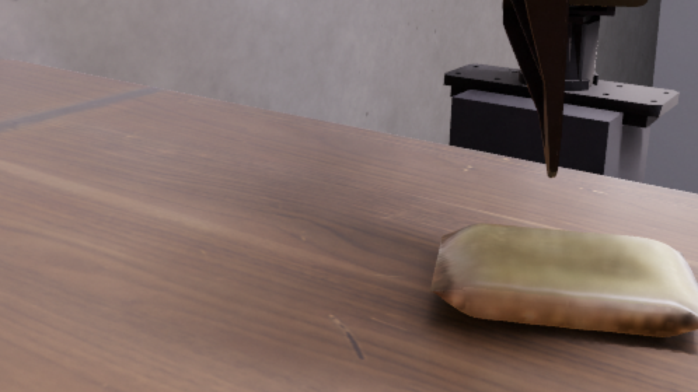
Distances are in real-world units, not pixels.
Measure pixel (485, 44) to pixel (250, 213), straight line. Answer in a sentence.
The direct distance between pixel (485, 44) and pixel (250, 213) works out to 1.449 m.

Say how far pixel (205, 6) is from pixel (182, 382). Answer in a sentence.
The vector from pixel (205, 6) to pixel (182, 382) has a length of 0.863 m.

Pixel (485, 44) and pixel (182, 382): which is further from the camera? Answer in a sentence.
Ranking pixel (485, 44) and pixel (182, 382) by depth, the farther comes out as pixel (485, 44).

